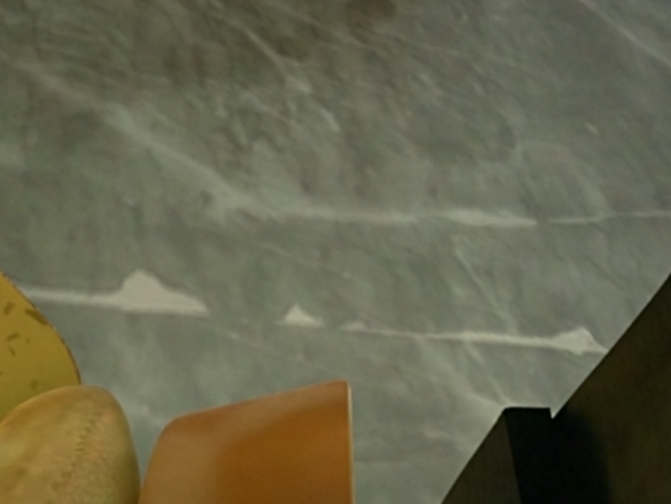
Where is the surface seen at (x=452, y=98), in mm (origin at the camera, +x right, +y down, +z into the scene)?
(37, -49, 298)

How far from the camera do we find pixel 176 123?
0.245m

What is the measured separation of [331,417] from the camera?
95 millimetres

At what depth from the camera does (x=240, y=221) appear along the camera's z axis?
237mm

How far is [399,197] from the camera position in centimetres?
26.5

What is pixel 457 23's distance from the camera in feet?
1.056

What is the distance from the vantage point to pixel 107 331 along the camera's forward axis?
20.5 centimetres

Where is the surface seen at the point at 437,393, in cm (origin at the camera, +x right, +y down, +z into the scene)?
(2.5, 3.5, 23.3)

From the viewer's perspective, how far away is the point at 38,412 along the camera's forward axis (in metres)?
0.115

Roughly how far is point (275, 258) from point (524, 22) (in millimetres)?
158

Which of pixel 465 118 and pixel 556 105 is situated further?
pixel 556 105

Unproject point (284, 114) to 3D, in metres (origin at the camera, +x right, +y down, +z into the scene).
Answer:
(-0.015, -0.039, 0.264)

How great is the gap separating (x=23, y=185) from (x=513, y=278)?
13.6cm

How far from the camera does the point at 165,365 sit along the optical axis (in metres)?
0.206

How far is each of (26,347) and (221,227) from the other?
0.274ft

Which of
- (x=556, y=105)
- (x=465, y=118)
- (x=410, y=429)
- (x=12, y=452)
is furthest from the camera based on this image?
(x=556, y=105)

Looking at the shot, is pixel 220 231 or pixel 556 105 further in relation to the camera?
pixel 556 105

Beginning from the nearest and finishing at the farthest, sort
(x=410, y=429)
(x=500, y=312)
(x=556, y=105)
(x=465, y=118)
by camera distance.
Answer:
1. (x=410, y=429)
2. (x=500, y=312)
3. (x=465, y=118)
4. (x=556, y=105)

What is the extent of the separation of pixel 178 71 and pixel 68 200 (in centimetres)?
5.7

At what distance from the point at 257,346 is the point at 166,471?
12.7cm

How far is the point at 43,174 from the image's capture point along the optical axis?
220mm

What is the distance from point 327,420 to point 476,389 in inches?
5.92
